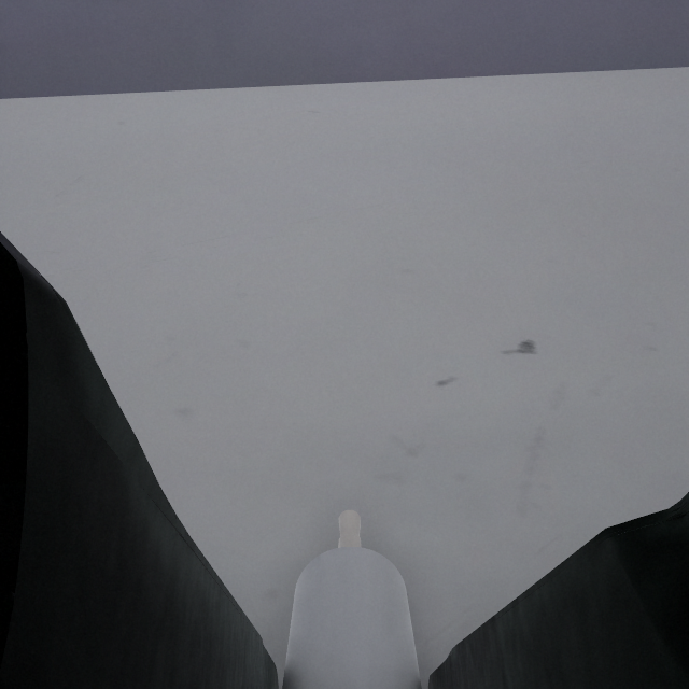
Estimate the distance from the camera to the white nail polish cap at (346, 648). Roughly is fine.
3in.
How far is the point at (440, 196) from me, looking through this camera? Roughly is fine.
11in.
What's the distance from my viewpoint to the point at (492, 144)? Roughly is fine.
13in.
